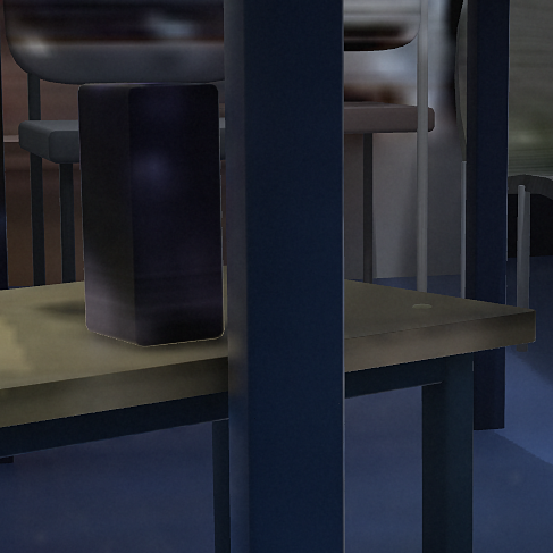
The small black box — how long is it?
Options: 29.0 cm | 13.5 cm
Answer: 13.5 cm
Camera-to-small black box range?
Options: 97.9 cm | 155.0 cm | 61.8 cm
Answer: 97.9 cm
